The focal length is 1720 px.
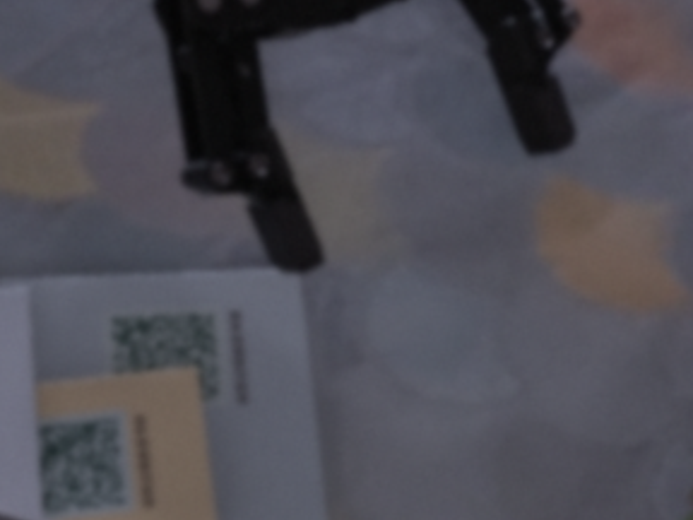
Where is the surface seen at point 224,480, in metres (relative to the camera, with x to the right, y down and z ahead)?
(-0.034, 0.062, 0.484)

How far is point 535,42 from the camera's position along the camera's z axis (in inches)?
17.59

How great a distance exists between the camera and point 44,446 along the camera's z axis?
1.549 feet

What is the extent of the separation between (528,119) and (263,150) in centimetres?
7.8

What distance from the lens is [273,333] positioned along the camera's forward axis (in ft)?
1.686

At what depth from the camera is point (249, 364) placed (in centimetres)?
50.7

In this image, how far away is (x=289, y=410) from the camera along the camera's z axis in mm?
499

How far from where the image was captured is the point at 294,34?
44.1 cm

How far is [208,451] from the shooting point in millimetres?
489

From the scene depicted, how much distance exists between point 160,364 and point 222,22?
0.428ft

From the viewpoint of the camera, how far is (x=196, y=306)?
517 mm

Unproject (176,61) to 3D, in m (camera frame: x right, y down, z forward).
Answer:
(-0.041, -0.048, 0.426)

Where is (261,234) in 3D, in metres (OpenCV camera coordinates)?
(-0.021, -0.006, 0.436)

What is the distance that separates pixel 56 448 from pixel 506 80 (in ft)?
0.515

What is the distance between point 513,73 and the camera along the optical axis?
0.452 metres
